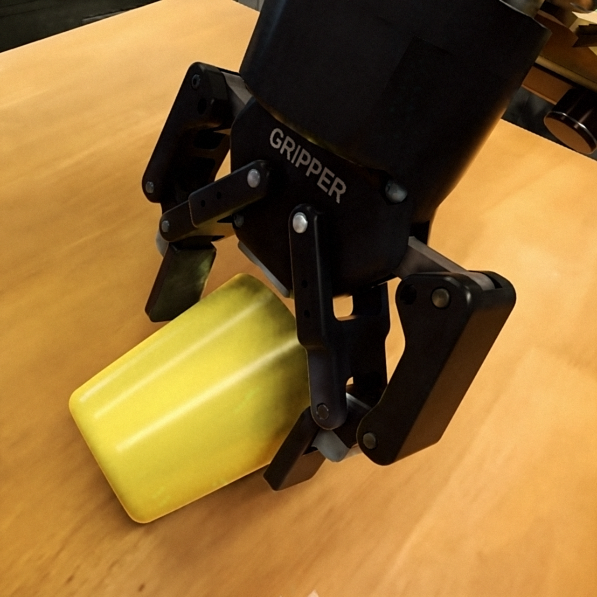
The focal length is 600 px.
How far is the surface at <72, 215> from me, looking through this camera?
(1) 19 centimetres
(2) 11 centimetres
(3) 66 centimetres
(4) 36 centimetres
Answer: 4
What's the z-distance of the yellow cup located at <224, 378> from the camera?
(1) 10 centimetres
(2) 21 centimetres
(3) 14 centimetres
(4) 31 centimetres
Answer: 2
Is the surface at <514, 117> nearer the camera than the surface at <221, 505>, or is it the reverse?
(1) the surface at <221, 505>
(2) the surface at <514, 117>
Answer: 1
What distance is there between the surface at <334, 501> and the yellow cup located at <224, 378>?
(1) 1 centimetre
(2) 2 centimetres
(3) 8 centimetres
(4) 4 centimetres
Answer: 3
